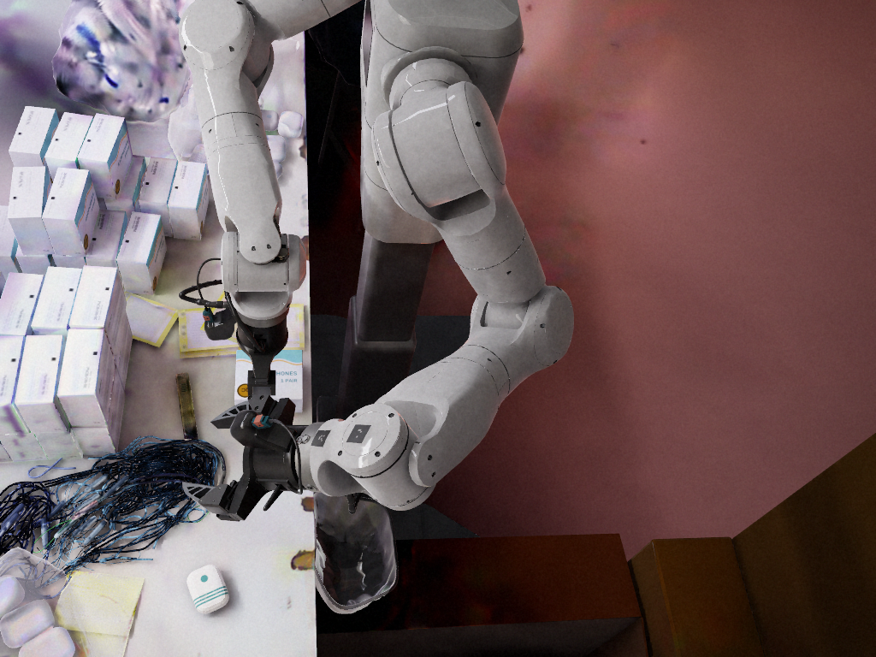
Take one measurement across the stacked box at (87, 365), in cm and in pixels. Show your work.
Real size ≈ 13.2 cm
Opposite edges: (79, 425), (92, 329)
Size in pixels = √((92 − 79)² + (425 − 329)²) = 97 px
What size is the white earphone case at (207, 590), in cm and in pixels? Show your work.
Real size ≈ 6.0 cm
Opposite edges: (199, 568), (215, 609)
Size in pixels = √((215 − 199)² + (609 − 568)²) = 44 px
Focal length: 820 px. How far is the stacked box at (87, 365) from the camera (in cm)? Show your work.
Depth = focal length × real size ÷ size in pixels = 820 × 13.2 ÷ 97 = 111.6 cm
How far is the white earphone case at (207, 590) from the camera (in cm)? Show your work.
Depth = focal length × real size ÷ size in pixels = 820 × 6.0 ÷ 44 = 111.8 cm
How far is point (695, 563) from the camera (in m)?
1.48
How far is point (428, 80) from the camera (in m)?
0.88
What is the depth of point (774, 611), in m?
1.39
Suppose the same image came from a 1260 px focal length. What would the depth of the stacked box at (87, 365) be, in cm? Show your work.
Depth = focal length × real size ÷ size in pixels = 1260 × 13.2 ÷ 97 = 171.5 cm
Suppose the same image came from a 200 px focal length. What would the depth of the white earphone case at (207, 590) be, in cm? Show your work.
Depth = focal length × real size ÷ size in pixels = 200 × 6.0 ÷ 44 = 27.3 cm
